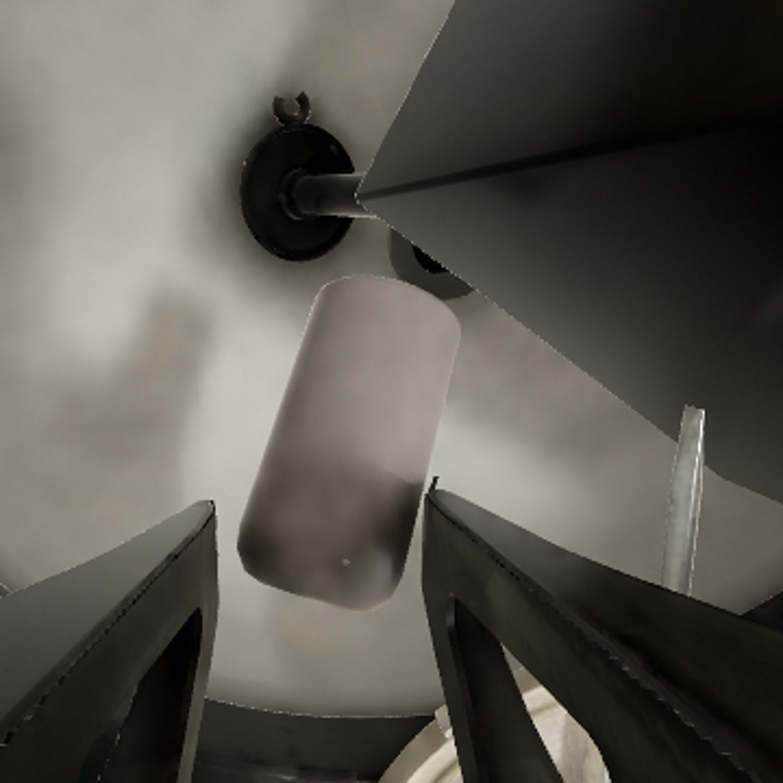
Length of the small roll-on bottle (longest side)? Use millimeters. 53
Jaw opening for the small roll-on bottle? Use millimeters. 27
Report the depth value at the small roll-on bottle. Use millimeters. 95
